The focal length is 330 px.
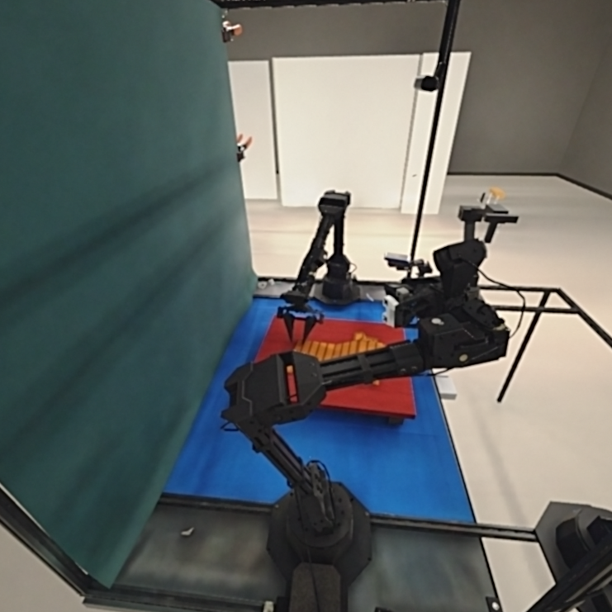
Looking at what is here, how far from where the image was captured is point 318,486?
1.856 feet

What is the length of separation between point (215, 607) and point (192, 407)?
1.516 feet

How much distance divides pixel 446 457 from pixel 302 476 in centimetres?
47.4

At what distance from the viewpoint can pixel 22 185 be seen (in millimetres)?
439

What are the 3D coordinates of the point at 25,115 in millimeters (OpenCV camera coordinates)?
(-369, -252, 437)

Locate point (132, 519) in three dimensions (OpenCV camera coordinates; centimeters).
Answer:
(-35.4, 43.8, 68.1)

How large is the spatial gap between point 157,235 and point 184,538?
25.72 inches

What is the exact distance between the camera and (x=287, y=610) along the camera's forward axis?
54.7cm

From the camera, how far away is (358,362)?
43.5cm

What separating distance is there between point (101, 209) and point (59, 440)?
38.3cm

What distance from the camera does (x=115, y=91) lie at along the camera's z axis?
1.960 ft

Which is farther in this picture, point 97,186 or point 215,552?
point 215,552

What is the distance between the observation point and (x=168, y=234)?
801 mm

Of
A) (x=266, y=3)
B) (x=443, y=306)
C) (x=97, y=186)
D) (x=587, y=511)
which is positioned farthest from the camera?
(x=266, y=3)

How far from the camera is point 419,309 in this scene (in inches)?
20.21

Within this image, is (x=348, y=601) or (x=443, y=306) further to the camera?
(x=348, y=601)

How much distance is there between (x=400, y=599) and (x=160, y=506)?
0.527 m

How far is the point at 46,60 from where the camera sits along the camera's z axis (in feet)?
1.519

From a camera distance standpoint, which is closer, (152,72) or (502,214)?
(152,72)

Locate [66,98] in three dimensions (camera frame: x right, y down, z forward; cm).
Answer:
(-35.9, -31.2, 49.8)

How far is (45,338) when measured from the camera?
19.00 inches

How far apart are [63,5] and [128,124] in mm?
178

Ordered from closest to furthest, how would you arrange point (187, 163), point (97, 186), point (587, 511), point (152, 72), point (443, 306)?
point (443, 306), point (97, 186), point (587, 511), point (152, 72), point (187, 163)
